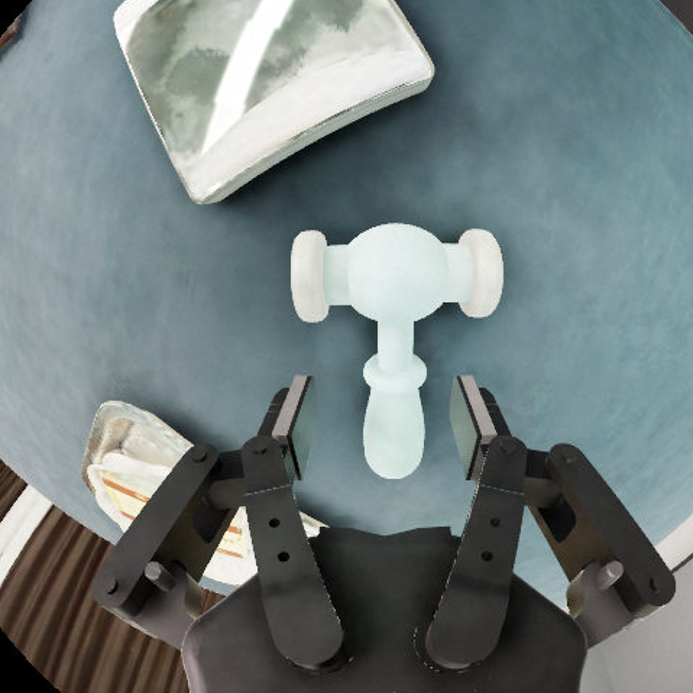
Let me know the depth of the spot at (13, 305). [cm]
16.8
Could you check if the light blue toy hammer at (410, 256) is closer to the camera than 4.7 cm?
no
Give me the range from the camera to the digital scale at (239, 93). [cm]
9.1
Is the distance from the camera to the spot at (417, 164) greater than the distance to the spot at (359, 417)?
no
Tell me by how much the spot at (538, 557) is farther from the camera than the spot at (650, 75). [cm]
18.4
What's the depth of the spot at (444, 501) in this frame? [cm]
20.6
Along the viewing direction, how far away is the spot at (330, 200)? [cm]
12.5
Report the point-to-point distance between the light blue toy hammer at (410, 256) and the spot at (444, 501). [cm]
17.8
